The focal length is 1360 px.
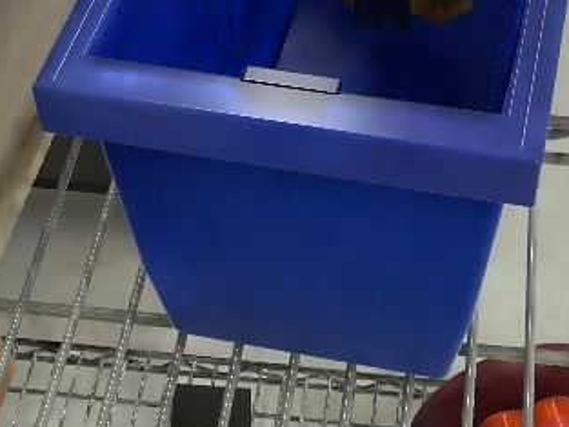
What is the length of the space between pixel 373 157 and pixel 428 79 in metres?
0.209

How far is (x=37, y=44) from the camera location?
0.531 m

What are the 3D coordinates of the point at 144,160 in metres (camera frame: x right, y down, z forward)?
(-0.041, -0.016, 0.399)

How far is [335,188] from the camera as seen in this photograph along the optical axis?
388 millimetres

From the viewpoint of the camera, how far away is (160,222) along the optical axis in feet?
1.384

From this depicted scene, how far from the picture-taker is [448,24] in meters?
0.576

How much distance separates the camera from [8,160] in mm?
517

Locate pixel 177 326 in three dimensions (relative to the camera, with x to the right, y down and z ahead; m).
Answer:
(-0.037, 0.039, 0.470)

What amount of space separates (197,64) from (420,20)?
0.450ft

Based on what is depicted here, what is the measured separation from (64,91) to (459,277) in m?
0.130

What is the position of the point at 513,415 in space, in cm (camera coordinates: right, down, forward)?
(14.3, 12.6, 85.2)

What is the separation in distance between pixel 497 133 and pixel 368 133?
0.108 ft

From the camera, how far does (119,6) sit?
401 millimetres

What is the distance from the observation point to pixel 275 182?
393 millimetres

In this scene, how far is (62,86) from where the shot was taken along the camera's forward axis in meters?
0.363

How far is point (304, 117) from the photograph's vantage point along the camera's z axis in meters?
0.352
